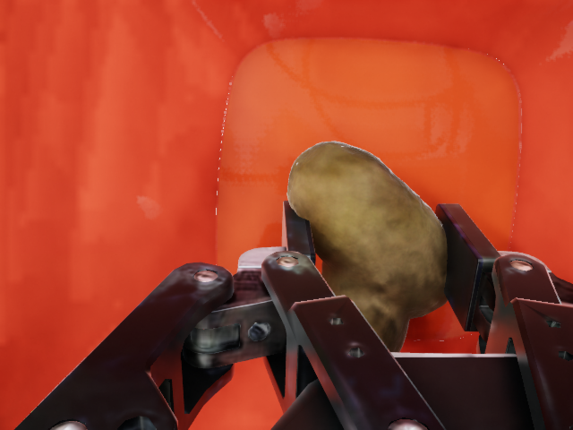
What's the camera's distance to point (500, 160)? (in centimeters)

About 18.7 cm.

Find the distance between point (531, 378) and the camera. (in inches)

Depth: 3.4 in.

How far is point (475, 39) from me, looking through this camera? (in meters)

Its depth is about 0.182 m.

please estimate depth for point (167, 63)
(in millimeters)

Around 175 mm.

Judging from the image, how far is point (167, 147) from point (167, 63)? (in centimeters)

That's roughly 2.7 cm.

